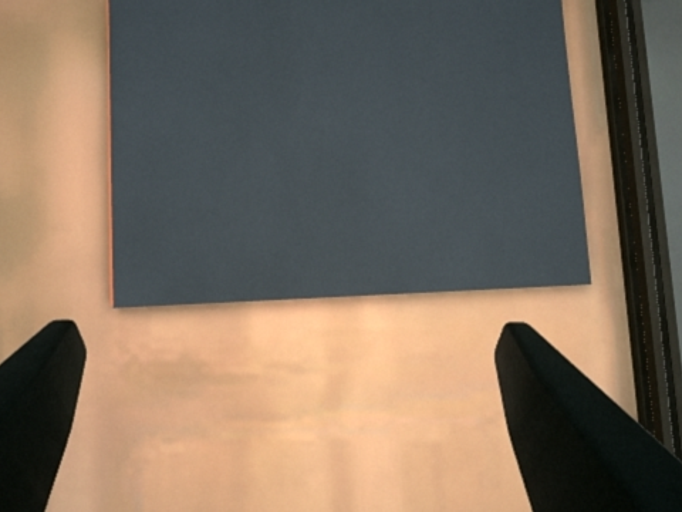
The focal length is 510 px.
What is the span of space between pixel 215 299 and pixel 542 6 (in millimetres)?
301

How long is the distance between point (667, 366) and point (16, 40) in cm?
45.4

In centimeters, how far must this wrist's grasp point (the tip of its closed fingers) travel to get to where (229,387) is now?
21.4

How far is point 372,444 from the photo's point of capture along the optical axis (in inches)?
12.38

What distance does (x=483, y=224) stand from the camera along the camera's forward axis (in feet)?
1.12

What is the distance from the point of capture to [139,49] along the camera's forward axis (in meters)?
0.30

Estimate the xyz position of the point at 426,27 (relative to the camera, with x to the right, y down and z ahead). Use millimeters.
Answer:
(57, -152, 346)

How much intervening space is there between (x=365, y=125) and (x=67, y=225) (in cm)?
19.1

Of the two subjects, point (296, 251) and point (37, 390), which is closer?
point (37, 390)

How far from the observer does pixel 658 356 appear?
344 mm

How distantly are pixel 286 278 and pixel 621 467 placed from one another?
0.810 ft

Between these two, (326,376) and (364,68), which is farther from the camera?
(364,68)

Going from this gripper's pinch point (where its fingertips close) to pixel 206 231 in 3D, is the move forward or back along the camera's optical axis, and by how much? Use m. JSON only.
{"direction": "forward", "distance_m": 0.198}

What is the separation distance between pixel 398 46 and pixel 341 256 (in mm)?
145

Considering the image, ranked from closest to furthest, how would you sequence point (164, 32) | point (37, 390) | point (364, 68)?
point (37, 390) < point (164, 32) < point (364, 68)

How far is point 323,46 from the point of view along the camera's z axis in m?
0.33

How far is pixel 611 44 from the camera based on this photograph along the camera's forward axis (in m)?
0.38

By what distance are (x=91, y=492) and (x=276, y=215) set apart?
0.617ft

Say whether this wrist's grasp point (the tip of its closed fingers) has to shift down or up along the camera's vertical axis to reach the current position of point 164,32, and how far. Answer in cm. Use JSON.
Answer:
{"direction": "up", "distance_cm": 15.4}

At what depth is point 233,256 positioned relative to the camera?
0.30 m

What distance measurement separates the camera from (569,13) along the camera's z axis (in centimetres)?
37.9

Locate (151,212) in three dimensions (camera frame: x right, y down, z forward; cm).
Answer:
(-11.1, -2.5, 29.1)

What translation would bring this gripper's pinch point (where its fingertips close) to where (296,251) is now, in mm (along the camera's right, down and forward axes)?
(-18, -20, 210)

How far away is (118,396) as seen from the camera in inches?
11.13

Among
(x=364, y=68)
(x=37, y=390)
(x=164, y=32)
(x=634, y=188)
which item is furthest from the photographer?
(x=634, y=188)

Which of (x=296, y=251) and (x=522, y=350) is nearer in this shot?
(x=522, y=350)

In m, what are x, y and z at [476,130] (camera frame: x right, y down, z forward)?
(0.089, -0.083, 0.347)
